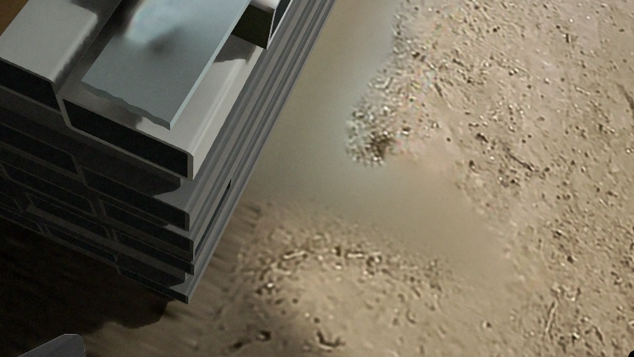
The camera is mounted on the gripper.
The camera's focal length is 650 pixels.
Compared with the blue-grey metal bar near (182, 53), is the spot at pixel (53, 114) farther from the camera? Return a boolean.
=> True
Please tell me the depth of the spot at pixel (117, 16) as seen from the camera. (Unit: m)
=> 0.324 m.
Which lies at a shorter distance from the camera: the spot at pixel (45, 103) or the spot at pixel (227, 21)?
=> The spot at pixel (227, 21).
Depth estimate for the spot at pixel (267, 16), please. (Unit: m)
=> 0.304 m.
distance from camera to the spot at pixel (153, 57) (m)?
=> 0.269 m.
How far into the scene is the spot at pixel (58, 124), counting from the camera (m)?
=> 0.358 m.
